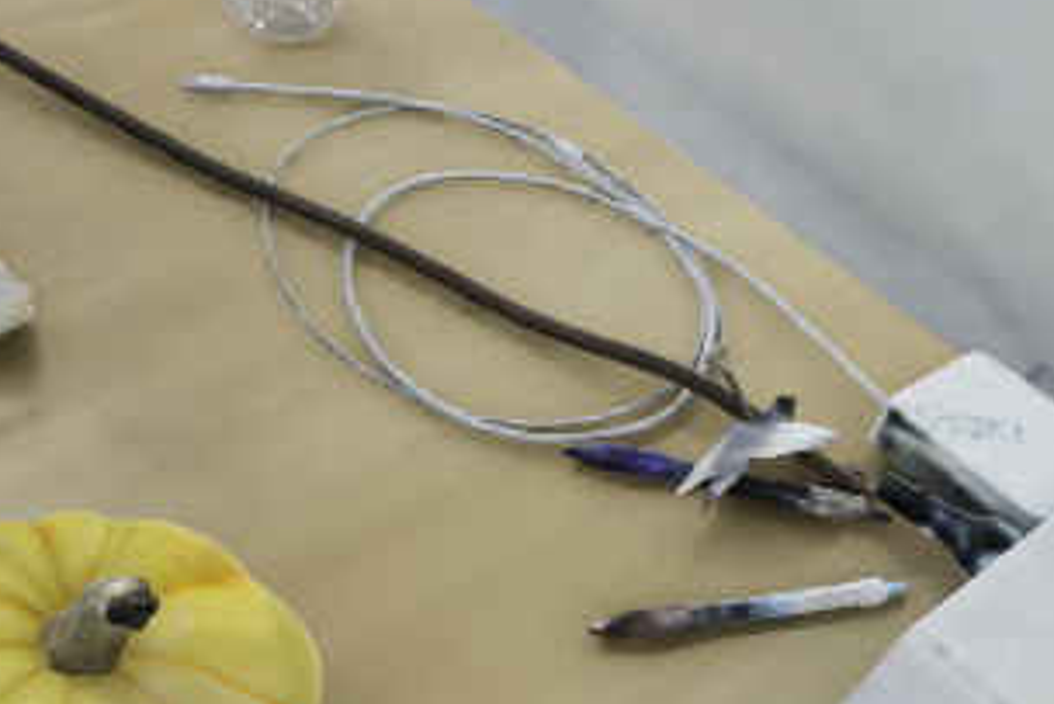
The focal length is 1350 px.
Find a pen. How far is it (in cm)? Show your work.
Position in the image: (774, 494)
Edges: (731, 482), (890, 517)
Apparent size = sqrt((890 - 731)^2 + (517 - 482)^2) = 163 px
Real size ≈ 7.1 cm
Distance from the camera = focal length * real size / apparent size = 1350 * 7.1 / 163 = 58.8 cm
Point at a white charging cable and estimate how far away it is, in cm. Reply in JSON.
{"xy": [310, 91], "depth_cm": 68.9}
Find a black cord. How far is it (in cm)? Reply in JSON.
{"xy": [178, 150], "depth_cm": 62.6}
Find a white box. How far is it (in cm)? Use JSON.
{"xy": [1024, 646], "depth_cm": 46.2}
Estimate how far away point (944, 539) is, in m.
0.542
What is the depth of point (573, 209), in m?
0.678
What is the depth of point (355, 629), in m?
0.482
